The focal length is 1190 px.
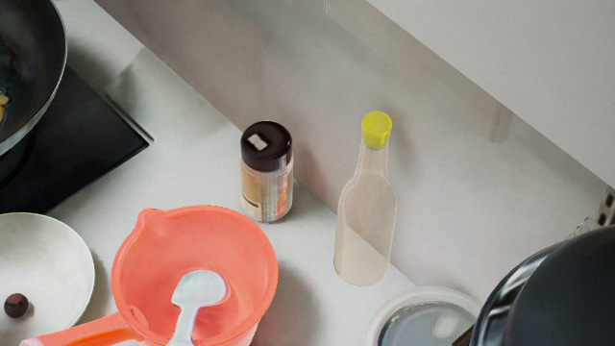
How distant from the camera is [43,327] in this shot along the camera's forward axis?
1.26m

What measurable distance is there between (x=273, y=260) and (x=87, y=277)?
211mm

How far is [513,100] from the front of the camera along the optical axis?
18.42 inches

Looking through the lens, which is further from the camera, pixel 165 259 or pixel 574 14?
pixel 165 259

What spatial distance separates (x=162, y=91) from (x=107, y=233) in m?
0.22

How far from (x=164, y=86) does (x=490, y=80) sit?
1037 mm

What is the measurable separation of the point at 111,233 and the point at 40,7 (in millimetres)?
271

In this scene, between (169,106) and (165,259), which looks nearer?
(165,259)

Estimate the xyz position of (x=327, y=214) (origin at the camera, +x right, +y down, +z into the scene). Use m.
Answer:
(0.023, 0.048, 1.364)

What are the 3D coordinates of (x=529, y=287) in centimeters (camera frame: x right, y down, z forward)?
(13.6, 7.0, 72.8)

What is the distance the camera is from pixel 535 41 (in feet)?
1.44

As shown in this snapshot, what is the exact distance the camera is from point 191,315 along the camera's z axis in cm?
118.8

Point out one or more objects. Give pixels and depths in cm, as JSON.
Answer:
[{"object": "spice jar", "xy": [263, 193], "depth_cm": 130.8}, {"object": "white spatula", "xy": [192, 299], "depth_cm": 126.6}, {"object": "grape", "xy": [15, 304], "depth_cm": 124.9}, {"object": "translucent bottle", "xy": [361, 241], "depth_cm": 123.3}]

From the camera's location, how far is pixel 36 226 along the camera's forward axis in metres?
1.31

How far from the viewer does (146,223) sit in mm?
1248

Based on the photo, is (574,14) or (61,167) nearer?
(574,14)

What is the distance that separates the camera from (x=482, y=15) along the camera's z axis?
0.45 metres

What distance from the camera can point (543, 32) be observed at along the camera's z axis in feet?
1.42
